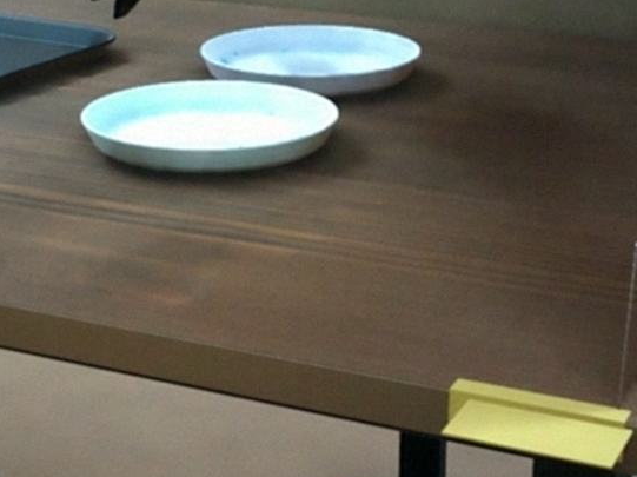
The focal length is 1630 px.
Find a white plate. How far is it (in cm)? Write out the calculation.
Position in the image: (225, 143)
Endpoints: (85, 127), (332, 127)
Size in pixels = 332 - 85 = 247 px
Real size ≈ 18.4 cm
Depth = focal length * real size / size in pixels = 1630 * 18.4 / 247 = 121.4 cm
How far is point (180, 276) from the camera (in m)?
0.94
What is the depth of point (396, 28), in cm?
157.1
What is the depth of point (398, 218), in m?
1.03
